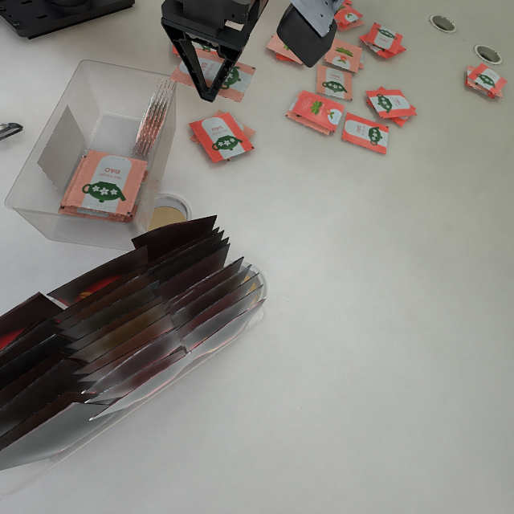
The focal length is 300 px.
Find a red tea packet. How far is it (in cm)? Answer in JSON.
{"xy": [224, 136], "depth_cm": 42.0}
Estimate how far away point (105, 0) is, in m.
0.486
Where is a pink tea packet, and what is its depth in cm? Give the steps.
Location: (97, 173)
Endpoints: (77, 176), (138, 189)
Apparent span = sqrt((138 - 77)^2 + (189 - 176)^2) = 62 px
Actual span ≈ 6.5 cm
Depth = focal length * actual span / apparent span = 300 * 6.5 / 62 = 31.5 cm
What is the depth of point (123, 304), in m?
0.226
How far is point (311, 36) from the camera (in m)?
0.234
